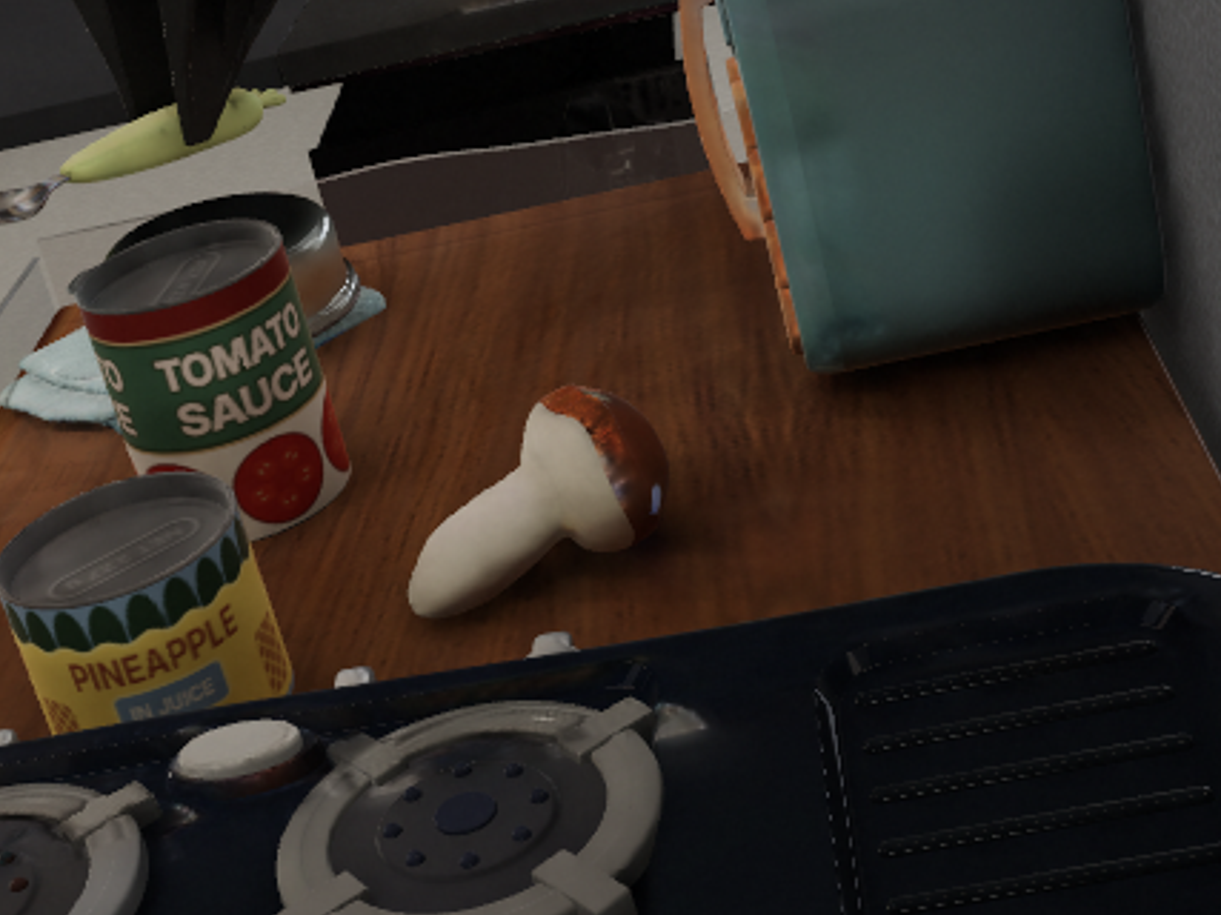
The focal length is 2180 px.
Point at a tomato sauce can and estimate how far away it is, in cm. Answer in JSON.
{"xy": [201, 330], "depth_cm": 64.6}
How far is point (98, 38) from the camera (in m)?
0.81
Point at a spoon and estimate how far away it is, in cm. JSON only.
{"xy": [98, 158], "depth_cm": 77.9}
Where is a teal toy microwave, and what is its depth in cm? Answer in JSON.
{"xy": [913, 184], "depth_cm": 61.6}
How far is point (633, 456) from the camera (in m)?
0.58
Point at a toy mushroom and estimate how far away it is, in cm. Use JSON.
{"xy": [576, 464], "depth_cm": 57.7}
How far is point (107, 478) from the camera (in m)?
0.74
